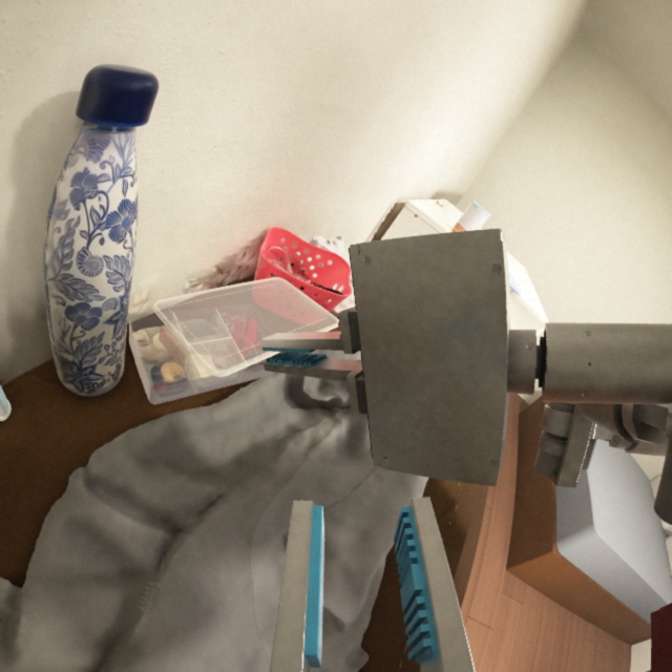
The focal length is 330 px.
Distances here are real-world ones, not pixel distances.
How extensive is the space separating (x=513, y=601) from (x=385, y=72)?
76.83 inches

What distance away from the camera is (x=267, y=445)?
0.307 m

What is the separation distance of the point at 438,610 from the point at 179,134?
331mm

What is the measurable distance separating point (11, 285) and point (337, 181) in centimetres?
50.4

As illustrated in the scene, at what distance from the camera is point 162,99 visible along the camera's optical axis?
18.5 centimetres

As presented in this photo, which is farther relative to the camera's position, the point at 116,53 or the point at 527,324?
the point at 527,324

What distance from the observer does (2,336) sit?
183 mm

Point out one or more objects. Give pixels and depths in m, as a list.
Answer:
- blue floral bottle (90, 254): 0.161 m
- clear box lid (204, 324): 0.247 m

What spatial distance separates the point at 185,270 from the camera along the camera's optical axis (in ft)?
1.229

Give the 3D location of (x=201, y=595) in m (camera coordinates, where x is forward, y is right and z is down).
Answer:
(0.163, -0.091, 0.176)

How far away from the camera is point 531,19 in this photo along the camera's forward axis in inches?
21.93

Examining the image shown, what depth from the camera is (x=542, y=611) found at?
3.482 ft

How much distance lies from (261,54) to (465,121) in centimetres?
92.3

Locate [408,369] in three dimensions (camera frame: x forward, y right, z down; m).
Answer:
(0.180, 0.040, 0.018)

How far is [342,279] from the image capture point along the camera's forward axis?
513 millimetres

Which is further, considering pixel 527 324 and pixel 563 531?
pixel 563 531

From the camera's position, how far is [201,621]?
0.152 m

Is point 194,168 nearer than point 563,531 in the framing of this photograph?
Yes
